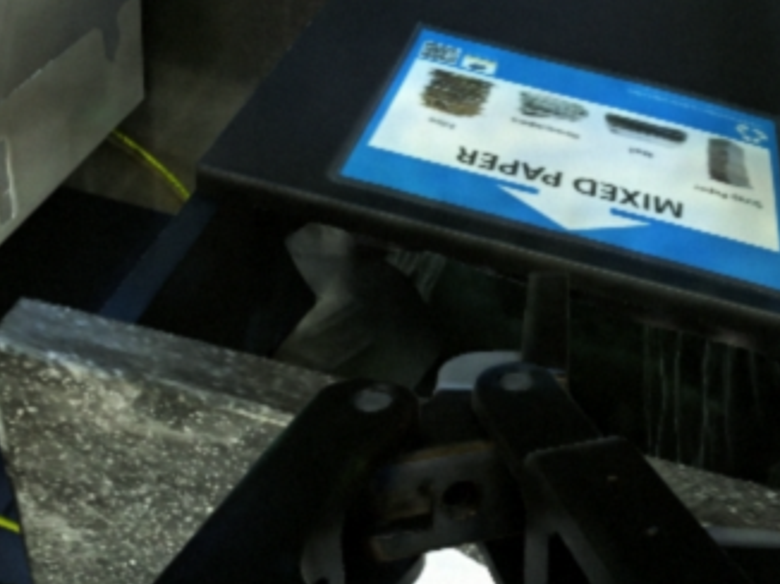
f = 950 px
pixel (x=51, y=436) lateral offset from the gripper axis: 253 millimetres left
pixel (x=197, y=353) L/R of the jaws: left
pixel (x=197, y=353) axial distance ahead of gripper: 205 millimetres
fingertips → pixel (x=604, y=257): 382 millimetres
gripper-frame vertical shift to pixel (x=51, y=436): 160 millimetres down
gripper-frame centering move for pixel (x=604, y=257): 1 millimetre right and 135 millimetres down
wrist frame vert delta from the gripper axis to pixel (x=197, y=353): 122 millimetres down
